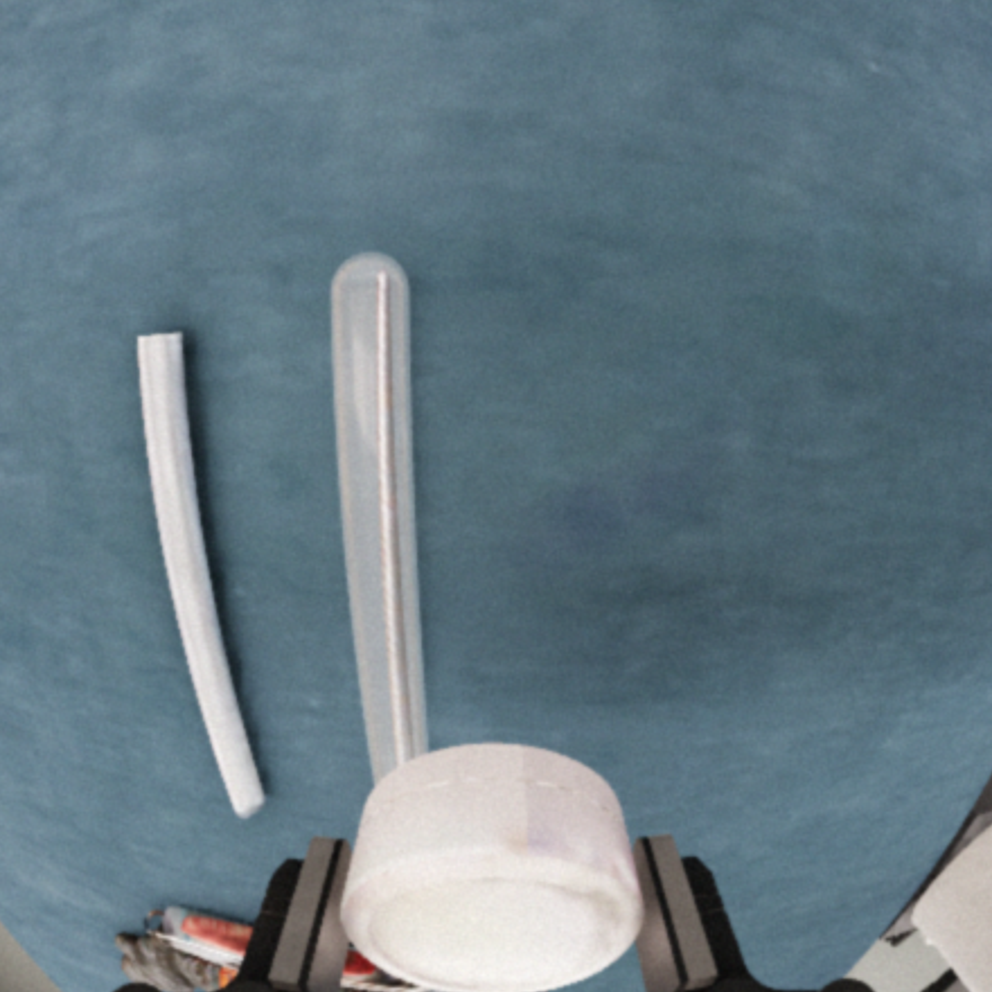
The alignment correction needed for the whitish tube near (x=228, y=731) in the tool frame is 95 millimeters left and 31 millimeters down.
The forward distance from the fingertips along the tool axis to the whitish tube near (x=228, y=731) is 78 millimeters.
